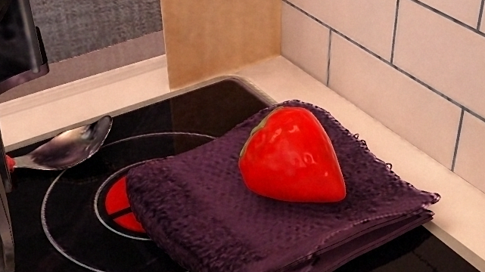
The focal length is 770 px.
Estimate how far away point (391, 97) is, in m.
0.393
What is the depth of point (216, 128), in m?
0.401
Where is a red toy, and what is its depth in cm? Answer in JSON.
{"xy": [289, 134], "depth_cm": 30.7}
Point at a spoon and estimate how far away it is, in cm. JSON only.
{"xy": [65, 146], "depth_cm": 38.6}
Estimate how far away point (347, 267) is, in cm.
31.5
